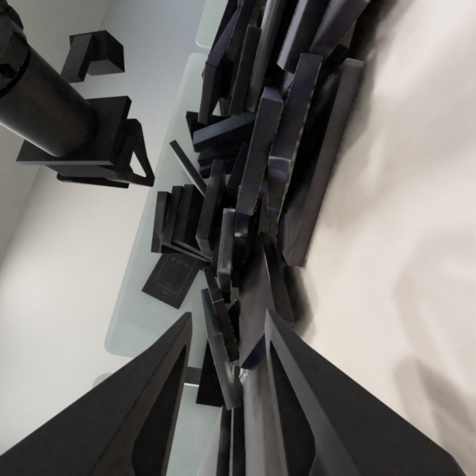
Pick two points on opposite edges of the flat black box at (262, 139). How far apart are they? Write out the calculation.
True size ≈ 13.4 cm
Edges: (244, 213), (275, 88)
Size in the image = sqrt((275 - 244)^2 + (213 - 88)^2) = 129 px
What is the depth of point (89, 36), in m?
0.197
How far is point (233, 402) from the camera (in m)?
0.256
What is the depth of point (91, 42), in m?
0.198
